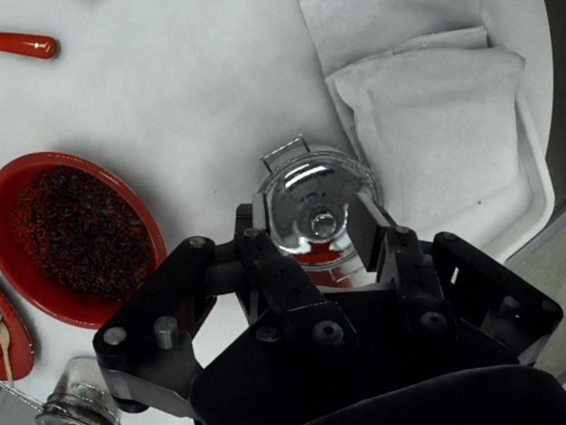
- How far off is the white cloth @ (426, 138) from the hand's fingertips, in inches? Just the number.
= 6
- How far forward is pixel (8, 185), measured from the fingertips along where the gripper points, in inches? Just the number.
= 3
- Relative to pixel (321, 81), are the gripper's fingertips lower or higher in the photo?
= Lower
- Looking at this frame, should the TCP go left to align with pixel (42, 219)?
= Yes
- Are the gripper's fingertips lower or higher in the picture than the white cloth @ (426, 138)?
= Lower
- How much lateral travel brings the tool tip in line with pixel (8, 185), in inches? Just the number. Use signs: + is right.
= -8
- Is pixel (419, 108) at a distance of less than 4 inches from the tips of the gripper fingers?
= No
